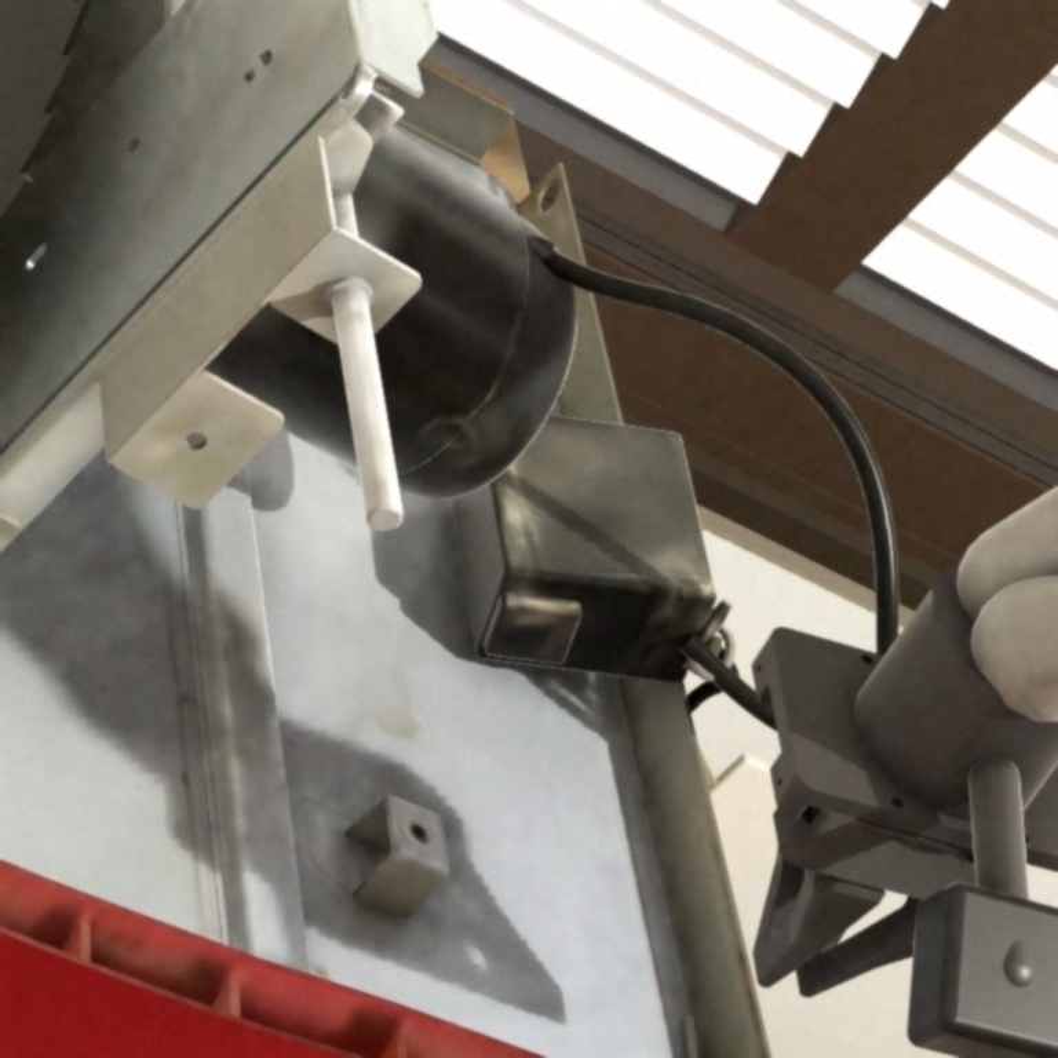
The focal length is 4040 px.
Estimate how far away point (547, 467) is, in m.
1.351
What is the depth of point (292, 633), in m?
1.277
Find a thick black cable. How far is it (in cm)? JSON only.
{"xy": [671, 303], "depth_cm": 127.4}
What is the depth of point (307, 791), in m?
1.224
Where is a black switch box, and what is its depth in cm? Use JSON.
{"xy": [602, 522], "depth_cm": 133.7}
